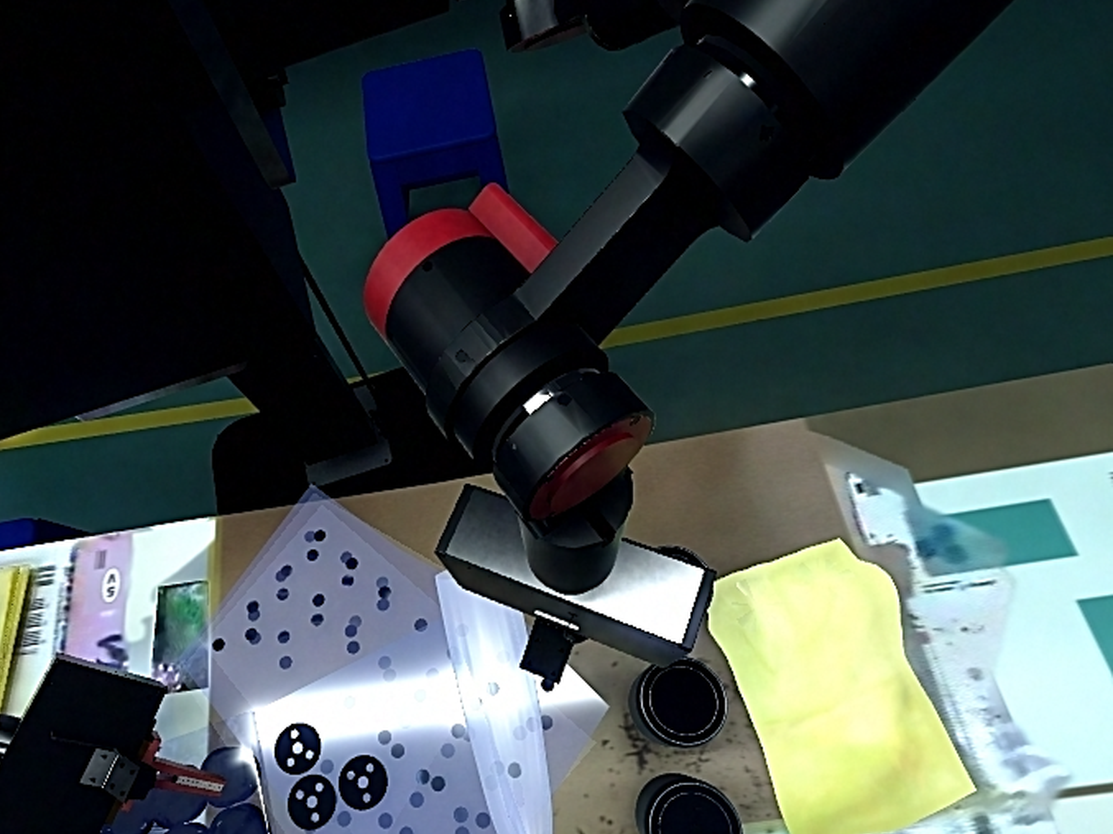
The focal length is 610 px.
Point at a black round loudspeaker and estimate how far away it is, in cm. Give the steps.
Pixel: (674, 714)
Edges: (631, 717), (724, 692)
Size in pixels = √((724 - 631)² + (717 - 692)²) = 96 px
Physical size ≈ 8.1 cm
Distance from the camera = focal length × physical size / size in pixels = 610 × 8.1 / 96 = 51.5 cm
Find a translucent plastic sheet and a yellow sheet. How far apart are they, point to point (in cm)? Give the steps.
Translucent plastic sheet: pixel (349, 571), depth ≈ 63.6 cm
Yellow sheet: pixel (898, 767), depth ≈ 51.1 cm
Difference across the image ≈ 51.2 cm
Depth difference = 63.6 - 51.1 = 12.5 cm
Distance = √(difference across the image² + depth difference²) = √(51.2² + 12.5²) = 52.7 cm
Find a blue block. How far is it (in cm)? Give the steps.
Pixel: (449, 96)
Edges: (368, 157), (496, 129)
Size in pixels = √((496 - 368)² + (157 - 129)²) = 131 px
Physical size ≈ 27.3 cm
Distance from the camera = focal length × physical size / size in pixels = 610 × 27.3 / 131 = 127.1 cm
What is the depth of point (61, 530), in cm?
112.2
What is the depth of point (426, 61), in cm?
135.4
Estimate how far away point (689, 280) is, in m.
1.599
